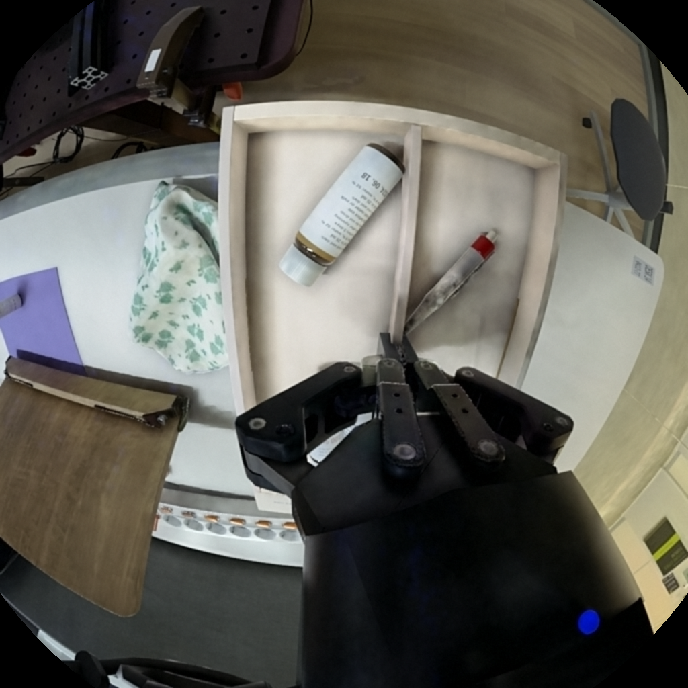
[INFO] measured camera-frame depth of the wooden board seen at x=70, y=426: 0.25 meters
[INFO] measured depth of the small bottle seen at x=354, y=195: 0.12 meters
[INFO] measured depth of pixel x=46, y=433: 0.23 meters
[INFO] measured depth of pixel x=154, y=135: 0.41 meters
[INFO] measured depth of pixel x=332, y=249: 0.13 meters
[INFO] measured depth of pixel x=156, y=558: 0.47 meters
